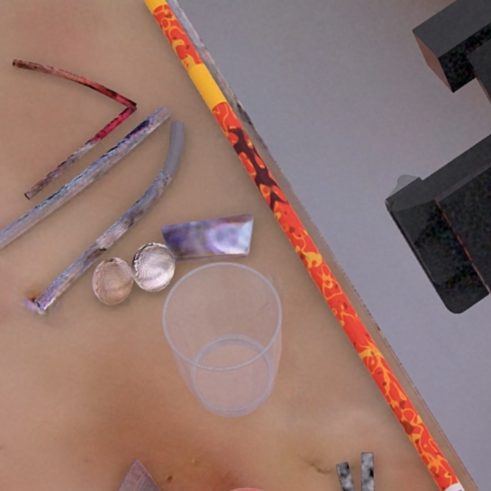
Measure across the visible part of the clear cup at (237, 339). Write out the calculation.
True size: about 7.5 cm
Endpoints: (165, 339), (281, 339)
Size in pixels = 281 - 165 = 116 px
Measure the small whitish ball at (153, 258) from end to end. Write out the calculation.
True size: about 3.4 cm
Endpoints: (153, 241), (153, 291)
Size in pixels = 291 - 241 = 50 px
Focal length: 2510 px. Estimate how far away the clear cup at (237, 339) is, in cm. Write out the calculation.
Distance = focal length * true size / size in pixels = 2510 * 7.5 / 116 = 162.3 cm
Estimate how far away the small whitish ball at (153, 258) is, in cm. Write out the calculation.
Distance = focal length * true size / size in pixels = 2510 * 3.4 / 50 = 170.7 cm
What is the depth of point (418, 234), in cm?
111.9
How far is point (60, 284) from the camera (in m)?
1.68
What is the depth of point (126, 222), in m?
1.70
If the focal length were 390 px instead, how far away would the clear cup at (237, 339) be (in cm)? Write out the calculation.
Distance = focal length * true size / size in pixels = 390 * 7.5 / 116 = 25.2 cm
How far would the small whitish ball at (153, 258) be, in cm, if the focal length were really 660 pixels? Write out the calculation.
Distance = focal length * true size / size in pixels = 660 * 3.4 / 50 = 44.9 cm
